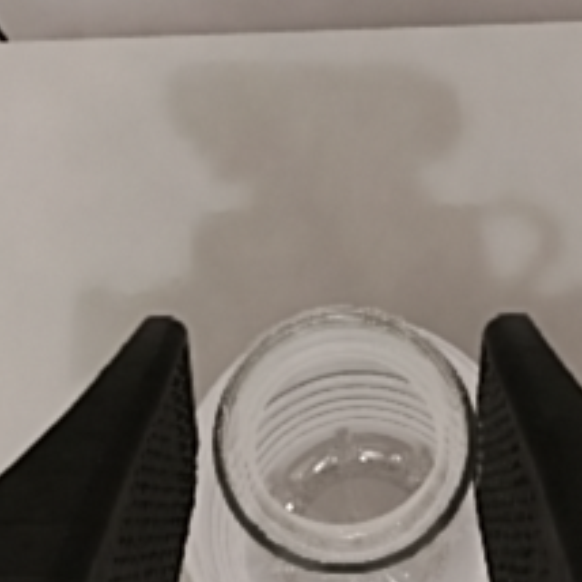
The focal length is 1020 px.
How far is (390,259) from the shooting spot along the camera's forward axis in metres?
0.304

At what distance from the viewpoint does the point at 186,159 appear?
318 mm

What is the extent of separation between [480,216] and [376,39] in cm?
6.8

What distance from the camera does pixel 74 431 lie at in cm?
9.6

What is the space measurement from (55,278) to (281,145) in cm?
7.9

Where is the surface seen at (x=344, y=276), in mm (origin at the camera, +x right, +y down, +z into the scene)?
(16, -5, 304)

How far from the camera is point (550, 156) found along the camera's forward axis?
0.308 metres

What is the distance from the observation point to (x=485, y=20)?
321 mm

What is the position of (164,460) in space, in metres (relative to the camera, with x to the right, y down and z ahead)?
(-0.013, 0.018, 0.107)

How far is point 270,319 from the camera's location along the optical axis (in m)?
0.302

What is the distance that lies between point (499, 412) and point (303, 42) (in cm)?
23.7

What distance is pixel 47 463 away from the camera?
91mm

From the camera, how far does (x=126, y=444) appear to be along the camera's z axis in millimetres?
95

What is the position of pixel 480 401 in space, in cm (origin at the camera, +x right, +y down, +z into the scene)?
(2.2, 1.3, 11.9)

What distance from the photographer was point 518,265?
29.9cm
